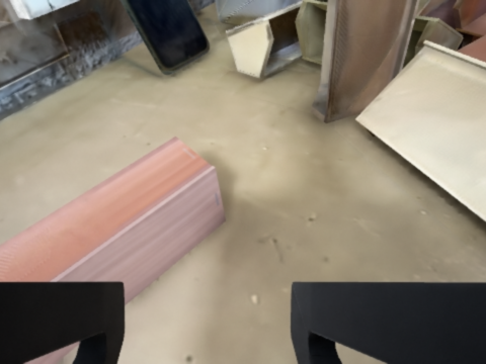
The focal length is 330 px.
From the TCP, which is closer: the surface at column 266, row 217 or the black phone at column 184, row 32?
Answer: surface at column 266, row 217
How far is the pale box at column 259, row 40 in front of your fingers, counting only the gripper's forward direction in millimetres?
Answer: 231
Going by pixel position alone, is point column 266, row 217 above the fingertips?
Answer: yes
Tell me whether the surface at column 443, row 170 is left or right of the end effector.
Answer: right
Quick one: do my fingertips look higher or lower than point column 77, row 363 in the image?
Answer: higher
